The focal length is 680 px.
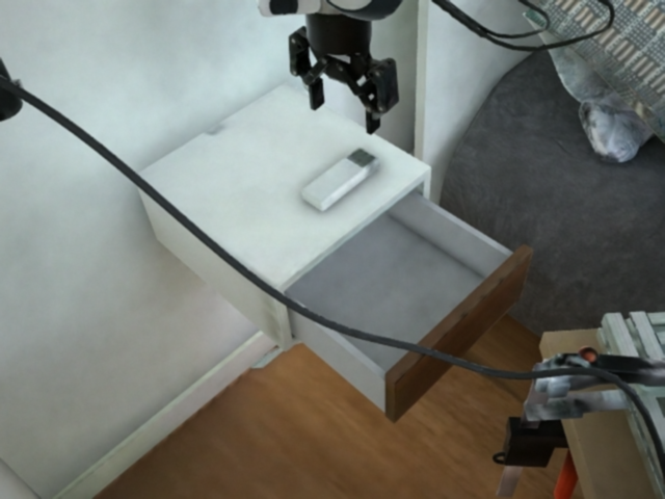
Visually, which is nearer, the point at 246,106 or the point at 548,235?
the point at 246,106

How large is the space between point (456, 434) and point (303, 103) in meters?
0.737

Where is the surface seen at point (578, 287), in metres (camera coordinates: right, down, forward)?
(0.424, 0.065, 1.181)

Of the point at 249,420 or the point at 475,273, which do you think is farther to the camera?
the point at 249,420

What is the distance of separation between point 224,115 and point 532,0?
640 mm

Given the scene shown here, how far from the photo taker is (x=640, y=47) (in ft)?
3.432

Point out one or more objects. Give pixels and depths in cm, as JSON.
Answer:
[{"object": "white remote control", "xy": [323, 185], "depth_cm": 94.0}]

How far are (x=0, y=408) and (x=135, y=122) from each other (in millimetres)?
496

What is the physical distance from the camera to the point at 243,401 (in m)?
1.462

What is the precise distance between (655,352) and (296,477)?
35.32 inches

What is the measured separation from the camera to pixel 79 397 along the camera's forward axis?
1178 mm

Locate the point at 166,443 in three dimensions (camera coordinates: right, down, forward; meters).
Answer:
(-0.341, 0.399, 1.410)

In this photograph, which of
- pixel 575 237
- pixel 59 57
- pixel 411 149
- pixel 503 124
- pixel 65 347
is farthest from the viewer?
pixel 411 149

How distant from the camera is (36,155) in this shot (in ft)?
2.865

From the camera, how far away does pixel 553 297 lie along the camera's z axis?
4.012 feet

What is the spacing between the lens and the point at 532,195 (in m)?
1.204

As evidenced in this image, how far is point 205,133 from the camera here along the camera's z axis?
1.057m

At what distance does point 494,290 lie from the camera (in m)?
0.863
